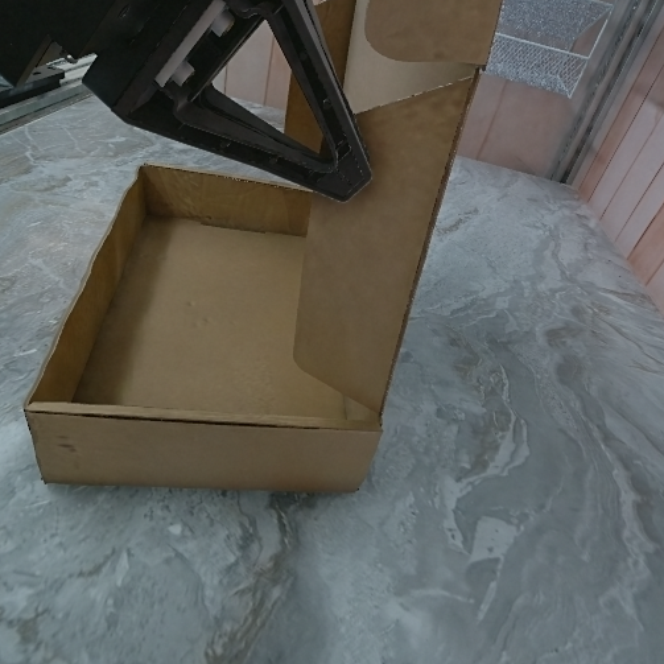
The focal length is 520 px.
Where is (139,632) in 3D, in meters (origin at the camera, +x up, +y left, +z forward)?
(-0.119, 0.076, 0.208)

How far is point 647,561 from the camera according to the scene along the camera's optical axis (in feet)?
0.936

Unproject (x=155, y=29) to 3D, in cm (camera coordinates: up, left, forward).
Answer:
(8.2, 4.8, 14.1)

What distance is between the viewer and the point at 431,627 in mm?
233

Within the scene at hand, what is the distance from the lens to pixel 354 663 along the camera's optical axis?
0.216 metres

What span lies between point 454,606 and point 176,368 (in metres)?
0.202

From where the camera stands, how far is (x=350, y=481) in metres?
0.272

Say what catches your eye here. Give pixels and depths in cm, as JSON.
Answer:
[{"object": "brown cardboard box", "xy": [281, 300], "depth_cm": 40.4}]

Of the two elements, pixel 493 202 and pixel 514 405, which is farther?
pixel 493 202

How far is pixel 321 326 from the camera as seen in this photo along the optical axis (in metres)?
0.229

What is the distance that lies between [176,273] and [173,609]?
250 millimetres

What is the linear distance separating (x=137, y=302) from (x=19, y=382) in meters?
0.095

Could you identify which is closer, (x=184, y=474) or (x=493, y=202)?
(x=184, y=474)

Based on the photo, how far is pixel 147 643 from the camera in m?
0.206

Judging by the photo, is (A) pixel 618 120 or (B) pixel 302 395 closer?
(B) pixel 302 395

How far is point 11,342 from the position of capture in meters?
0.314

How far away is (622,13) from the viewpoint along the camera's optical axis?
741mm

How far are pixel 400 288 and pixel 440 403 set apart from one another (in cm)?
16.0
